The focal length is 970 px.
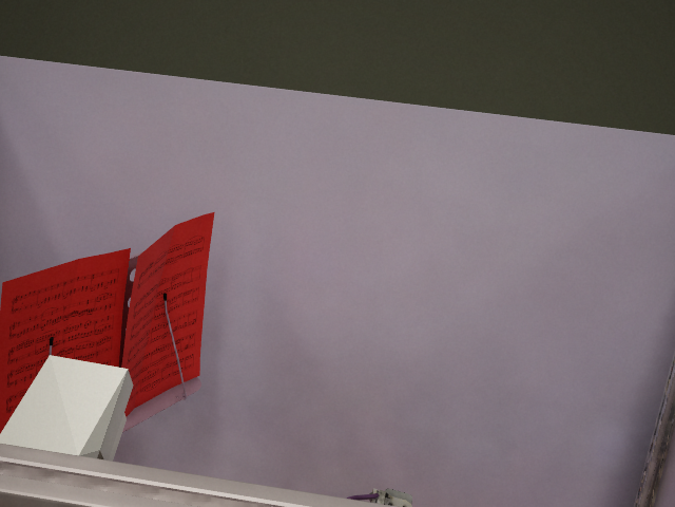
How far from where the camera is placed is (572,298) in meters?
1.586

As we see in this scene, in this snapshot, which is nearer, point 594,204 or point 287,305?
point 594,204

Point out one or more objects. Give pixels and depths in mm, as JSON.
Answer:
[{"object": "music stand", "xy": [135, 419], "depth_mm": 1491}]

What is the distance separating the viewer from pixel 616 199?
4.938ft

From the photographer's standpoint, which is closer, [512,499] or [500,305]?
[500,305]

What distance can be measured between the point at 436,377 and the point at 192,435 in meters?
0.477

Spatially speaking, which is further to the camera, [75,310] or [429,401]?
[429,401]

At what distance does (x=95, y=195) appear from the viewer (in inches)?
64.37

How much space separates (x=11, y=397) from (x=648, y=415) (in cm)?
103.6

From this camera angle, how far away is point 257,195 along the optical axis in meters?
1.591

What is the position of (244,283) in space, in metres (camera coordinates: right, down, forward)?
(-0.160, 0.051, 1.664)

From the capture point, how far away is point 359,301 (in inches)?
64.80

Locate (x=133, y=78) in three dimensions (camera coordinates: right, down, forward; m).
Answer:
(-0.323, -0.276, 1.538)

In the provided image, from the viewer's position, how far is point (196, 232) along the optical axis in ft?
4.920

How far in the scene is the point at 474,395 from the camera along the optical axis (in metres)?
1.690

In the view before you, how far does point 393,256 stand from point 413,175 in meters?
0.145

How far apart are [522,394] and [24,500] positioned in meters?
1.260

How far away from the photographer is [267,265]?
1643 millimetres
